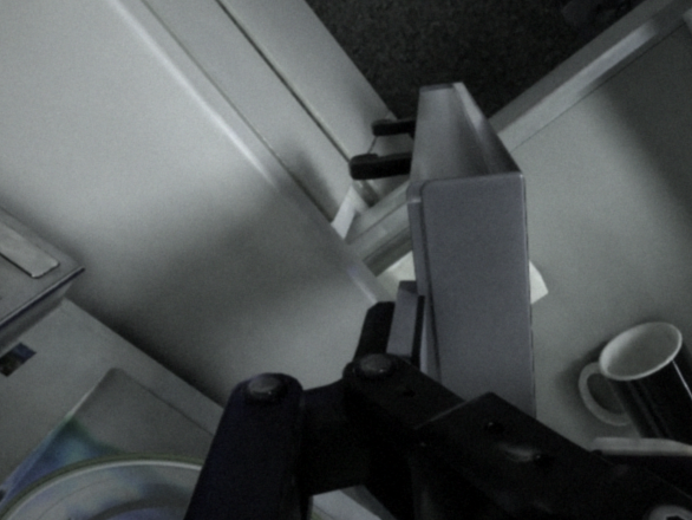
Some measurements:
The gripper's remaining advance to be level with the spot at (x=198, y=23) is 35.3 centimeters.
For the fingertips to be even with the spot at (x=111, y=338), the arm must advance 19.7 centimeters.
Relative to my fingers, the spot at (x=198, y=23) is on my left.
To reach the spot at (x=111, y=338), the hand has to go left.
